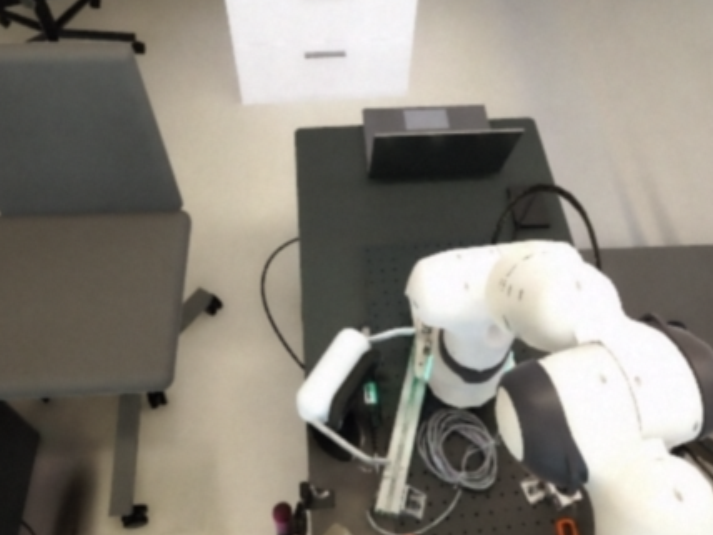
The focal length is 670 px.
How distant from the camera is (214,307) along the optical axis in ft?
6.868

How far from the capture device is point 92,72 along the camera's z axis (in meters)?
1.325

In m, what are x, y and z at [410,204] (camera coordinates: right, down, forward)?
(0.124, -0.146, 1.499)

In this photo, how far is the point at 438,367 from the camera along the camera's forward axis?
3.813ft

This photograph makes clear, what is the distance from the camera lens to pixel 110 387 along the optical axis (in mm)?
1526

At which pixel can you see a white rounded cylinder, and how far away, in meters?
(329,395), 1.115 meters

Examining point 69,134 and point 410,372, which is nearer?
point 410,372

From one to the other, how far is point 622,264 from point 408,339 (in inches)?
48.72

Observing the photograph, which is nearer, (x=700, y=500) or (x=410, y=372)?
(x=700, y=500)

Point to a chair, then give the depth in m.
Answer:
[67, 120], 1.442 m

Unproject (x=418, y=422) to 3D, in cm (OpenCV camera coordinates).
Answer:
(11.6, 27.8, 124.5)

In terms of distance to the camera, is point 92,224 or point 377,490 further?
point 92,224

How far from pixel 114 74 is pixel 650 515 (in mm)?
1214

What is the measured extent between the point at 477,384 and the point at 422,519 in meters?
0.243

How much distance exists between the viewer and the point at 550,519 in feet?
3.828

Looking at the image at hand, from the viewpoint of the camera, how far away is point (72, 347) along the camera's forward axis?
155.4 cm

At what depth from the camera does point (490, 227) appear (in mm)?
1471

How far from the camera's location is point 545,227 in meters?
1.466

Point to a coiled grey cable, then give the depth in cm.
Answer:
(453, 422), 123.8 cm

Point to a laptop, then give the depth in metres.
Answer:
(417, 127), 1.594 metres

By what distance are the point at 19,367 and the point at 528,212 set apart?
3.849 feet
